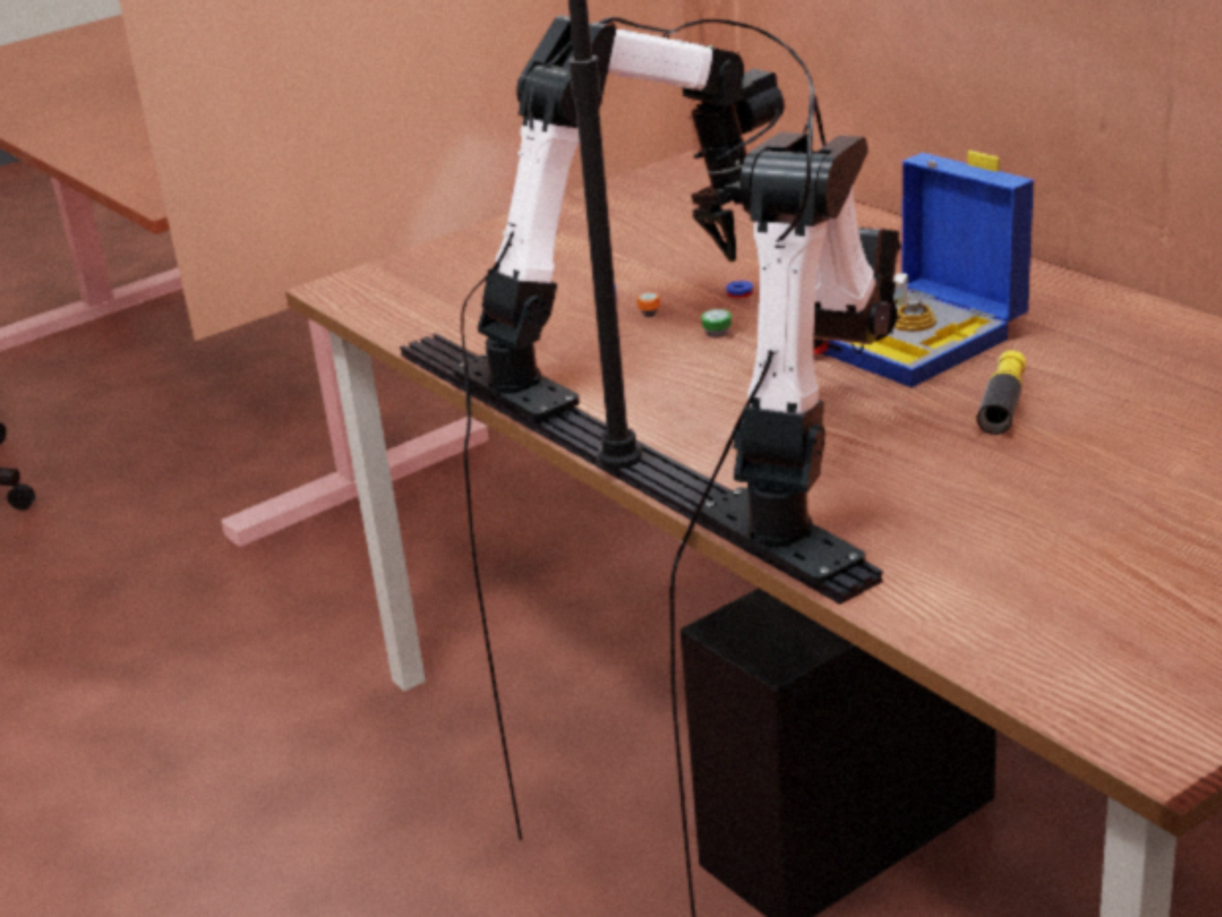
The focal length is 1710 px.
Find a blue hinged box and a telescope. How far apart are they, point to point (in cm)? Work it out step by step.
Blue hinged box: at (941, 239), depth ≈ 229.4 cm
Telescope: at (996, 420), depth ≈ 201.9 cm
Offset across the image ≈ 25.1 cm
Depth offset = 229.4 - 201.9 = 27.5 cm
Distance = √(offset across the image² + depth offset²) = √(25.1² + 27.5²) = 37.2 cm
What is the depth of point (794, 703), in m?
2.188
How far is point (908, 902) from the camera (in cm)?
238.6
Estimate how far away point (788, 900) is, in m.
2.328
